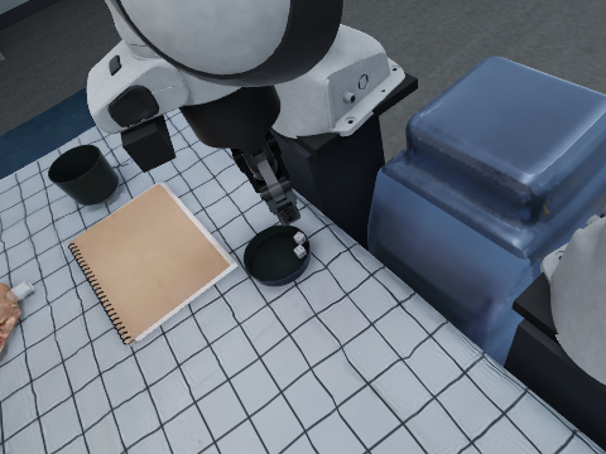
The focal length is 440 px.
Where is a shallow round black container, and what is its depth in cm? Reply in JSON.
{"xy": [270, 262], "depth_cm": 52.6}
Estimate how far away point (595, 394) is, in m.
0.40
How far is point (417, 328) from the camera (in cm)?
44.9
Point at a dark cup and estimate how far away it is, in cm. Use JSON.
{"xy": [83, 179], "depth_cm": 59.4}
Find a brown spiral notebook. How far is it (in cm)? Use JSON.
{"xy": [136, 285], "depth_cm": 53.5}
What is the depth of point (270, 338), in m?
0.47
